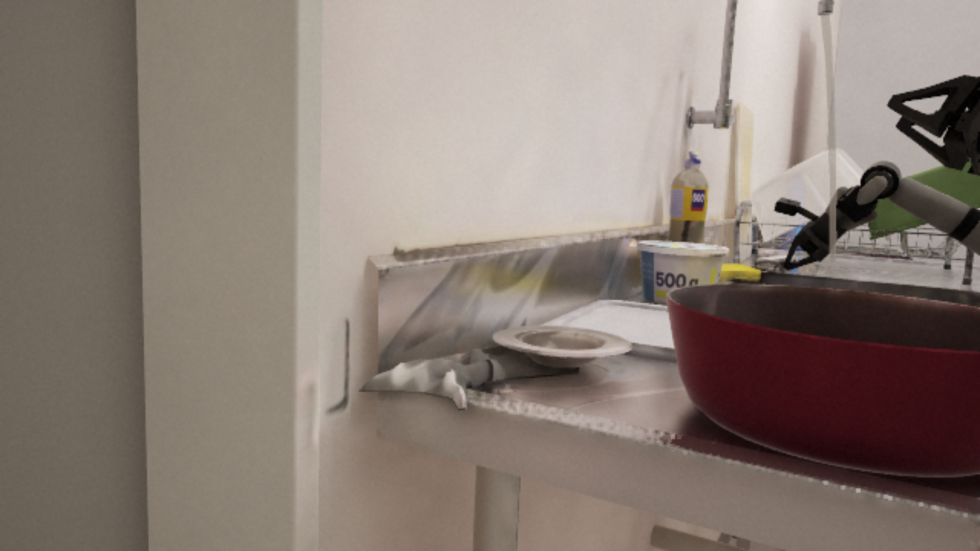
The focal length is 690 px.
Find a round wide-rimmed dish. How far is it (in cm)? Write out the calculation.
Location: (547, 340)
Edges: (504, 346), (632, 346)
Apparent span = 632 - 504 = 128 px
Real span ~ 11.0 cm
Distance = focal length * real span / apparent span = 690 * 11.0 / 128 = 59.3 cm
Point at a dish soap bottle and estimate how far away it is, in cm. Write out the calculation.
Location: (686, 225)
Edges: (669, 204), (707, 206)
Apparent span = sqrt((707 - 669)**2 + (206 - 204)**2) = 38 px
Real span ~ 5.9 cm
Distance = focal length * real span / apparent span = 690 * 5.9 / 38 = 107.1 cm
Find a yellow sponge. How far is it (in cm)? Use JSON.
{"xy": [741, 271], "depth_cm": 124.9}
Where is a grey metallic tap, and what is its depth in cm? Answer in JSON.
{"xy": [725, 120], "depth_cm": 119.6}
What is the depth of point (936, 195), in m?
1.25
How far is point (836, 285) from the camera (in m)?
1.38
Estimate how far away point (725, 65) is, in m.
1.19
